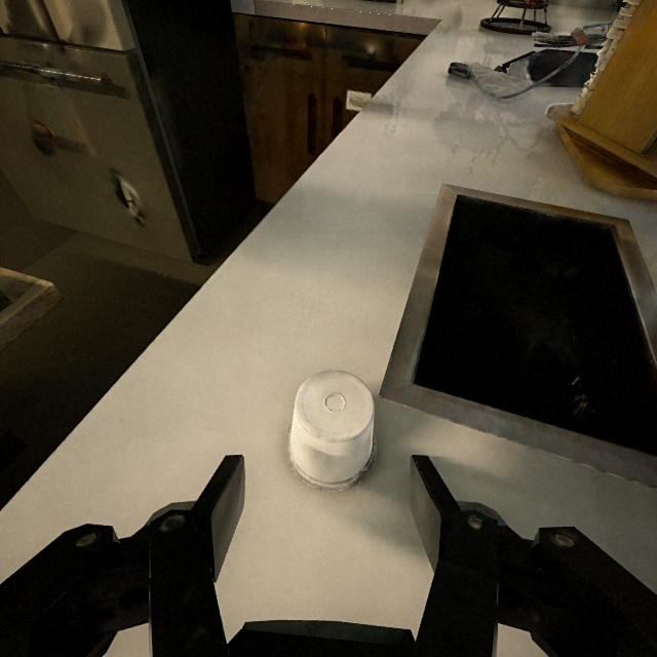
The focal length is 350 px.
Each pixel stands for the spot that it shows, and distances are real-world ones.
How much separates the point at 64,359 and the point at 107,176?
70.7 cm

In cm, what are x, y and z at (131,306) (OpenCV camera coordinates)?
(-80.4, -9.0, 144.7)

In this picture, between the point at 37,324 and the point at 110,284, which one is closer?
the point at 37,324

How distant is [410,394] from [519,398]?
1.114ft

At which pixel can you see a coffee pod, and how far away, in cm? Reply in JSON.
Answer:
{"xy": [332, 420], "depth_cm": 15.5}

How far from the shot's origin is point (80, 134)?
125.5cm

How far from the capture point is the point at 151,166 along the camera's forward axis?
1245 millimetres

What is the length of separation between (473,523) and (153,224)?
163.4 cm

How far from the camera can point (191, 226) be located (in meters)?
1.480

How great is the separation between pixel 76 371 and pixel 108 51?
3.287 ft

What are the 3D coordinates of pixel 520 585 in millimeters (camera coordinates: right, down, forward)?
(45, 60, 83)

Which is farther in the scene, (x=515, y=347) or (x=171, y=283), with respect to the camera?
(x=171, y=283)

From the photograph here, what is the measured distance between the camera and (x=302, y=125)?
152.0cm

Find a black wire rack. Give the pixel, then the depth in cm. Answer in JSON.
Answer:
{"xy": [518, 3], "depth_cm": 98.2}

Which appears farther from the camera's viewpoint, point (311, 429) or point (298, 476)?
point (298, 476)

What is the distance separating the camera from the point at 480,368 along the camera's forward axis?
601mm

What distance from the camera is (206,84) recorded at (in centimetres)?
132.7

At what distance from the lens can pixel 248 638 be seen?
0.065 metres

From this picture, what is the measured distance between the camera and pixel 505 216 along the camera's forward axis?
0.378 m
